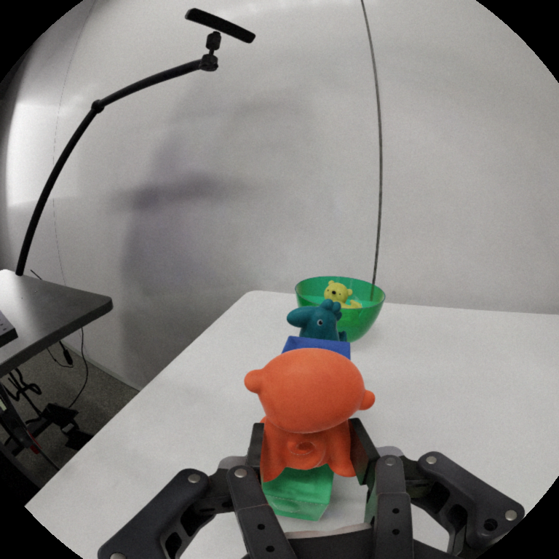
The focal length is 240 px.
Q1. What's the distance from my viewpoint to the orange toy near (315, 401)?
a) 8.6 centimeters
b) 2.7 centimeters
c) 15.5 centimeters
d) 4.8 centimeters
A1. a)

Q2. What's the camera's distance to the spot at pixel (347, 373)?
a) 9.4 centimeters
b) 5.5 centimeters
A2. a)

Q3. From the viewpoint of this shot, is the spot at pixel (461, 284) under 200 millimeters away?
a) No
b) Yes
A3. a)

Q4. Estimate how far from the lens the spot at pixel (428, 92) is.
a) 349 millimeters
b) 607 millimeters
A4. a)

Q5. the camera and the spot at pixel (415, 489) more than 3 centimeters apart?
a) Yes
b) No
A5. a)

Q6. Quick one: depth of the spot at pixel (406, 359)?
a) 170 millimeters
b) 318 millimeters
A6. b)

